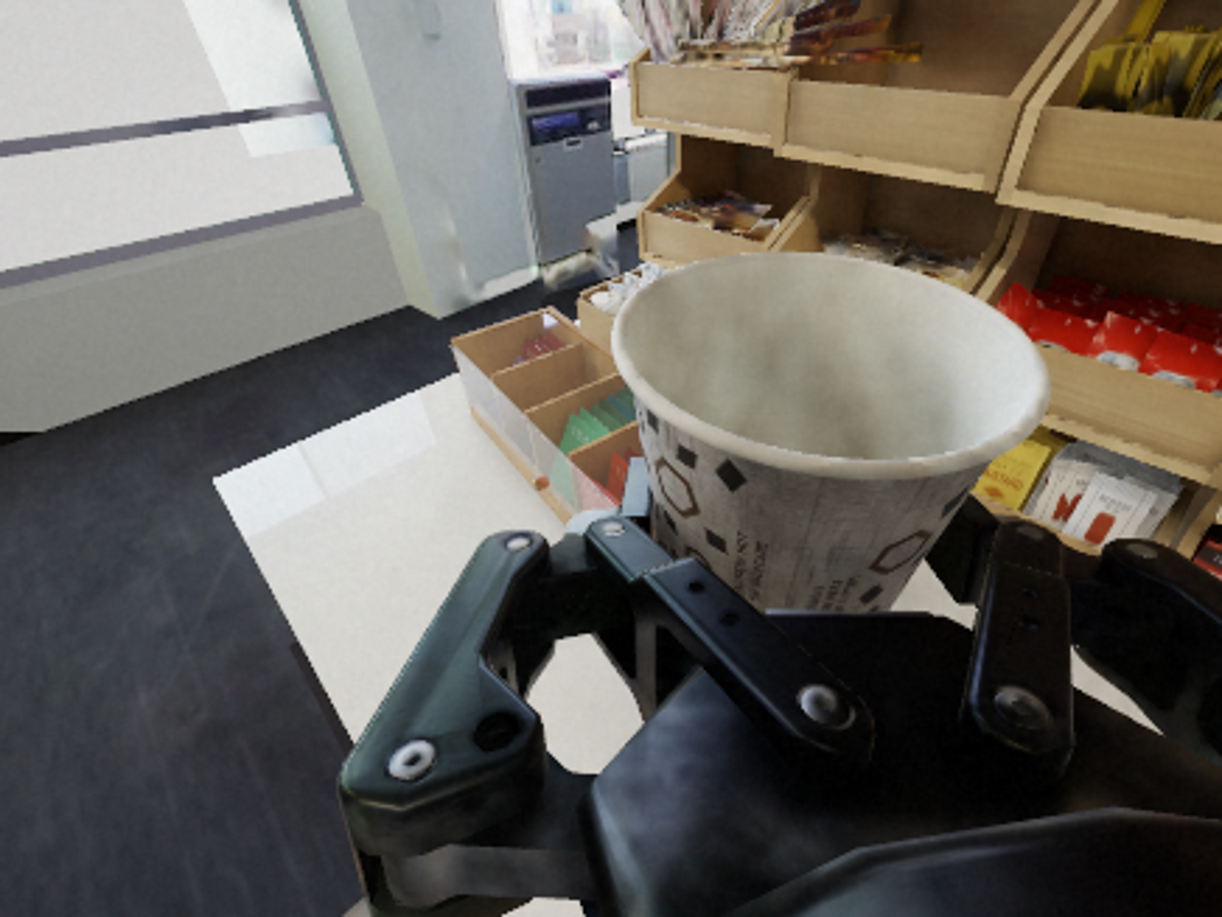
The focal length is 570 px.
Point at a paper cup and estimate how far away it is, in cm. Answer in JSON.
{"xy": [864, 408], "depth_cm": 16.7}
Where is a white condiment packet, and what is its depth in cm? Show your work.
Location: (1111, 517)
Edges: (1093, 546), (1125, 482)
Size in the image = √((1125 − 1093)² + (546 − 482)²) = 72 px
Real size ≈ 5.1 cm
Distance = focal length × real size / size in the image = 570 × 5.1 / 72 = 40.4 cm
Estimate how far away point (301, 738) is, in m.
1.192
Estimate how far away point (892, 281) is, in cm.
14.8
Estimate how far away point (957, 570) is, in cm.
13.4
